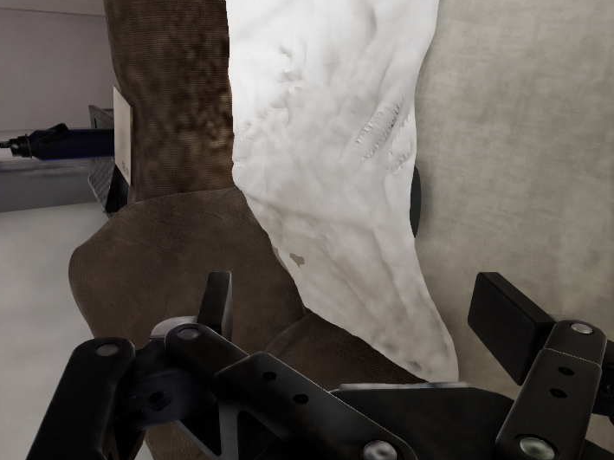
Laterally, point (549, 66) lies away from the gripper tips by eight centimetres right.
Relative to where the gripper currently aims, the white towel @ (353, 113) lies two centimetres right and five centimetres up.
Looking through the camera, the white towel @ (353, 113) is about twenty-four centimetres away.
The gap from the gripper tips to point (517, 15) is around thirteen centimetres.
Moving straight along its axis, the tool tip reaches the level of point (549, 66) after four centimetres.
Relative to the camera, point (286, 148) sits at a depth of thirty centimetres.
